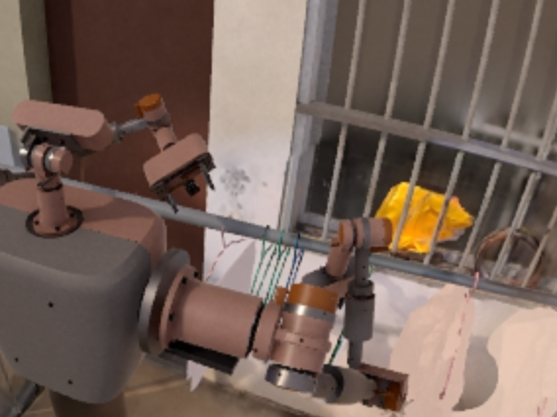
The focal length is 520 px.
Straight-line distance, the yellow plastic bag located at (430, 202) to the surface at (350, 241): 93 cm.
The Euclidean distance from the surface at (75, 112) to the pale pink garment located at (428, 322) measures 118 cm.
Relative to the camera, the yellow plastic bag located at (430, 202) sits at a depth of 178 cm.
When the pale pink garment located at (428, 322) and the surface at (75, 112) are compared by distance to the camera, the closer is the surface at (75, 112).
